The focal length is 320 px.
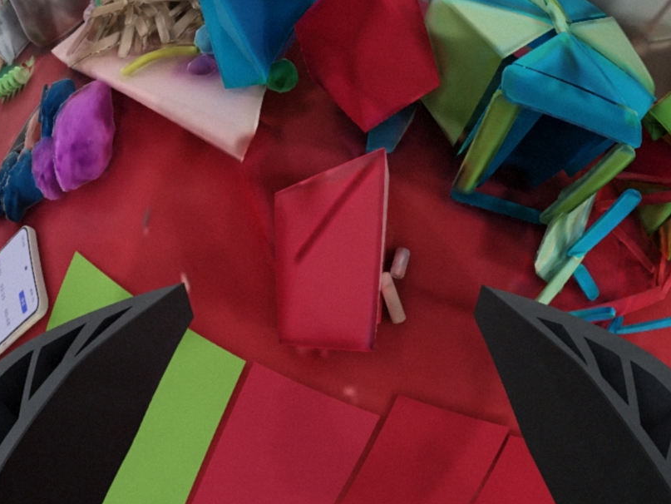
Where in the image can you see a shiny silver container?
(50, 3)

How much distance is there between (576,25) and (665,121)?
8.3 centimetres

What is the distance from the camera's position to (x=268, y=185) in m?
0.19

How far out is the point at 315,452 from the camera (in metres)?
0.15

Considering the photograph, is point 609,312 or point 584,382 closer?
point 584,382

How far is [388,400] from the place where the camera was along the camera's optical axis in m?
0.16

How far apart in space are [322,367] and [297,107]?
0.17 m

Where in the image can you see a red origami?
[372, 47]

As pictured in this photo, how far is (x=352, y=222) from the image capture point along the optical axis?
0.384 ft

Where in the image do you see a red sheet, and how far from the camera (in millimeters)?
(447, 453), 150 millimeters

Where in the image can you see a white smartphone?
[4, 303]

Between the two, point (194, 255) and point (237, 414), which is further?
point (194, 255)

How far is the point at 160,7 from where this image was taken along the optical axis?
185 millimetres

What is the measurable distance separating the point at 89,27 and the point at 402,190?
0.34 m

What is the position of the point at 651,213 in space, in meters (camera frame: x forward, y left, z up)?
(0.160, -0.244, 0.023)

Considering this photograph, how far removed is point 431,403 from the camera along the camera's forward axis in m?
0.16

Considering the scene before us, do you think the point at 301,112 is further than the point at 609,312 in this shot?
Yes

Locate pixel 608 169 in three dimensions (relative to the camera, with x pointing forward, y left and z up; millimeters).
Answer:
(107, -126, 35)

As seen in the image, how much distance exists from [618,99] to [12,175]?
421 mm

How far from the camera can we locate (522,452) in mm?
147

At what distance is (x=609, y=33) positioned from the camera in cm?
11.2
